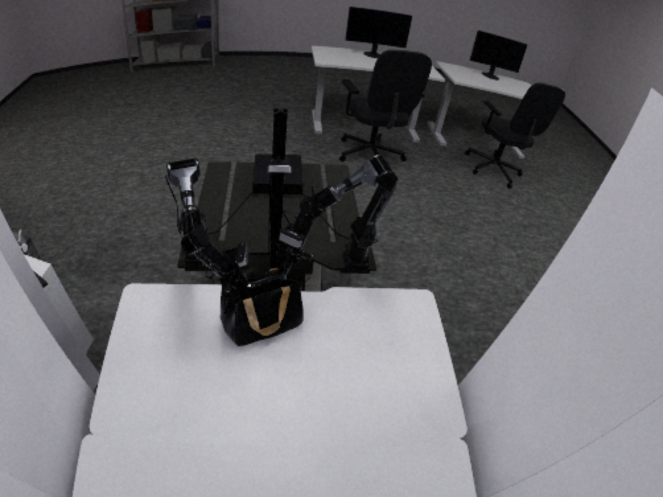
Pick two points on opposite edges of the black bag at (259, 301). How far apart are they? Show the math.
Actual size ≈ 21.3 cm
Edge pixels: (248, 278), (275, 335)
Size in pixels = sqrt((275 - 248)^2 + (335 - 278)^2) = 63 px
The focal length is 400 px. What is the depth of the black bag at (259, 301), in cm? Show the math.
Depth = focal length * actual size / size in pixels = 400 * 21.3 / 63 = 135.2 cm
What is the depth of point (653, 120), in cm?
47.8
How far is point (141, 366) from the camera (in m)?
1.22
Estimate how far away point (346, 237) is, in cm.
160.3
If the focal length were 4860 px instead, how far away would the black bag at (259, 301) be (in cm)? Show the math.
Depth = focal length * actual size / size in pixels = 4860 * 21.3 / 63 = 1643.1 cm
